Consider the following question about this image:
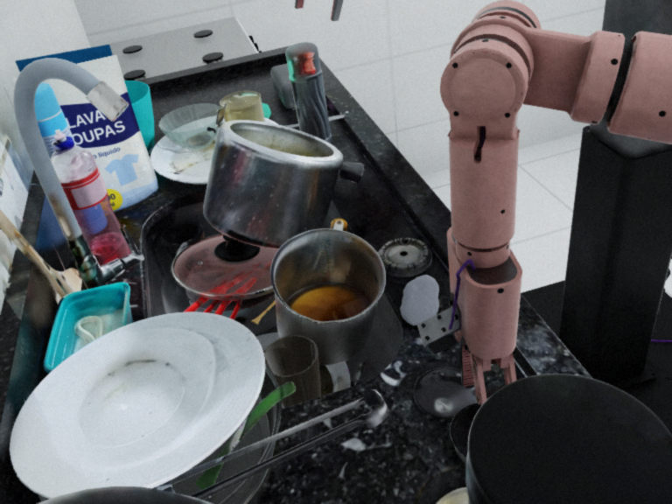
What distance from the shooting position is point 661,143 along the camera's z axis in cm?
102.0

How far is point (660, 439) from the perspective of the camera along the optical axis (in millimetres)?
285

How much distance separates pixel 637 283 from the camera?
1.188m

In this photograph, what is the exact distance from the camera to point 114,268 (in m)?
0.850

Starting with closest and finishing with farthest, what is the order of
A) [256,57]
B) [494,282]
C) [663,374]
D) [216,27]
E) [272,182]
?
[494,282], [272,182], [663,374], [256,57], [216,27]

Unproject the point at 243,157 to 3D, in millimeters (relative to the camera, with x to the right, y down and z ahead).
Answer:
(-133, -135, 896)

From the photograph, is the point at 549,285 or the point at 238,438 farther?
the point at 549,285

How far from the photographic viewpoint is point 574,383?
31.6 centimetres

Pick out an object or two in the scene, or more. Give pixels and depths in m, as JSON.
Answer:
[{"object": "metal pot", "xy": [311, 276], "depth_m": 0.928}, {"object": "aluminium pressure cooker", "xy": [290, 196], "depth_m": 0.915}, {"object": "green utensil", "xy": [278, 393], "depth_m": 0.623}, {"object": "tap spout", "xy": [24, 108], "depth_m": 0.677}]

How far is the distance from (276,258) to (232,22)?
142.1 centimetres

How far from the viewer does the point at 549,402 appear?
309 millimetres

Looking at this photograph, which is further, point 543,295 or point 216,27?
point 216,27

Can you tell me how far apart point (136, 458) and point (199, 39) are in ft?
5.191

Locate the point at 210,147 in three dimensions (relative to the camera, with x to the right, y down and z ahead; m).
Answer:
(-0.245, -0.204, 1.215)

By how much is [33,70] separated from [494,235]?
495mm

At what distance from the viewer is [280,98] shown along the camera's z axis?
1368 millimetres

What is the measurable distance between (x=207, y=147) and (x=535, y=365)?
0.790 metres

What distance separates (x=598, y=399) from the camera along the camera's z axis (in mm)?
306
